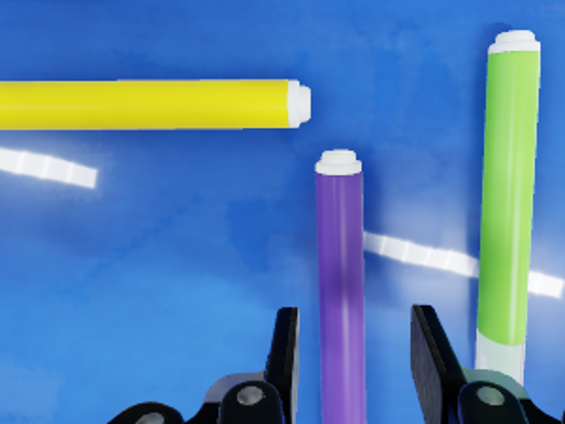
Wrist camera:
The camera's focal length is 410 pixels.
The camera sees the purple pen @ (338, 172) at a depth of 126 millimeters.
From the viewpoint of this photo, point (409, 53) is 128 millimeters away.
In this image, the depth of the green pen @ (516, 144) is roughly 118 millimeters.
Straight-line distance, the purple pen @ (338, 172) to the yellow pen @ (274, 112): 27 millimeters.
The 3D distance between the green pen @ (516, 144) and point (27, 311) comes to 177 millimeters.
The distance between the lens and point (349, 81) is 133 millimeters.
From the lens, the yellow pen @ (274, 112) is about 123 millimeters away.
